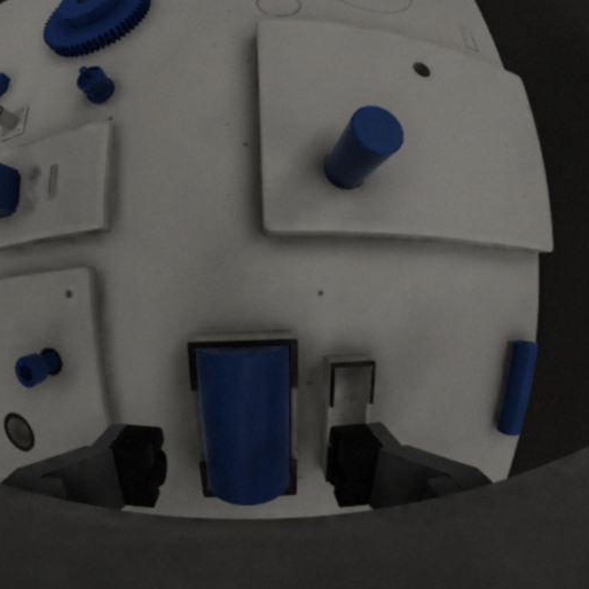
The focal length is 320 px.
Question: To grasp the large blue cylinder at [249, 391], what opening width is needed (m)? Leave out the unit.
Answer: 0.03

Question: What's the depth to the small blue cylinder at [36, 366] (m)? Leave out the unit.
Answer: 0.10

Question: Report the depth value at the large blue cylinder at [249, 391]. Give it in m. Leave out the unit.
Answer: 0.10

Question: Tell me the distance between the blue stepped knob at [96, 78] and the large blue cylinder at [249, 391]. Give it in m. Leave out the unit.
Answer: 0.15

